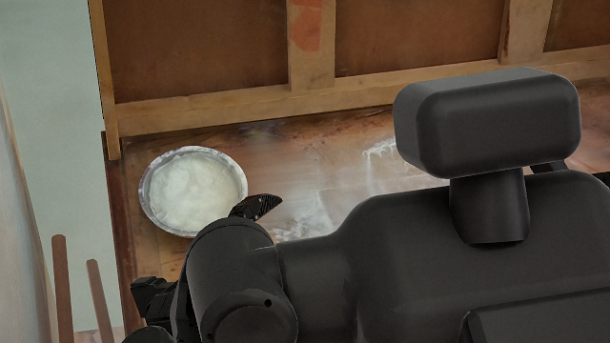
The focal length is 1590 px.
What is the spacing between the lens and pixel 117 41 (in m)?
2.15

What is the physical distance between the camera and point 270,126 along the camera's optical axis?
2.34 meters

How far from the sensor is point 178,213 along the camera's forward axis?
2.20m

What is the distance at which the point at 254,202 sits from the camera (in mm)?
1979

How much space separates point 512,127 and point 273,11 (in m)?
0.85

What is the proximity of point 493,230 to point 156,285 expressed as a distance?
2.205 ft

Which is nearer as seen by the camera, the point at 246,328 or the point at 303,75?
the point at 246,328

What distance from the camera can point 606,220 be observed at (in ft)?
4.62

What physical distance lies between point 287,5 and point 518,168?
2.628 feet

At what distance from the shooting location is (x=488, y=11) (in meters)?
2.23

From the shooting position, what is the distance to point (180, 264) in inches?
86.40

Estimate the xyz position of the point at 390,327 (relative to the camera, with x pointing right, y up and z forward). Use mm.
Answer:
(72, -132, 1344)

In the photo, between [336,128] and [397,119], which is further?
[336,128]

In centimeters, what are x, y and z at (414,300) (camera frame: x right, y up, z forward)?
(9.2, -10.9, 134.6)

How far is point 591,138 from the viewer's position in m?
2.34

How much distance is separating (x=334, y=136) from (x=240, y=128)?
138 millimetres

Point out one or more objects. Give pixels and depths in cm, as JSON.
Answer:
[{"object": "grey bowl", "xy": [168, 156], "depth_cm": 223.9}]
